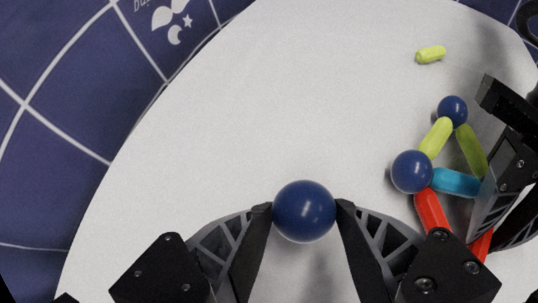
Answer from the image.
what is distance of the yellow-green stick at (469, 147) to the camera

15.4 centimeters

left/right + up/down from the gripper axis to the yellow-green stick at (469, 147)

14.9 centimeters right / 2.7 centimeters up

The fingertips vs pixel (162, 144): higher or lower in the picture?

lower

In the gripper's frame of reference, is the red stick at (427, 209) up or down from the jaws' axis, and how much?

1.2 centimeters down

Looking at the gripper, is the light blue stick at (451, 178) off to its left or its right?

right

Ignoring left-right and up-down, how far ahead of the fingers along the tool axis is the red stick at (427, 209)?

2.0 centimeters

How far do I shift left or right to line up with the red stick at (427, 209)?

9.1 centimeters right

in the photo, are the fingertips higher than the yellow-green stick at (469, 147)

no

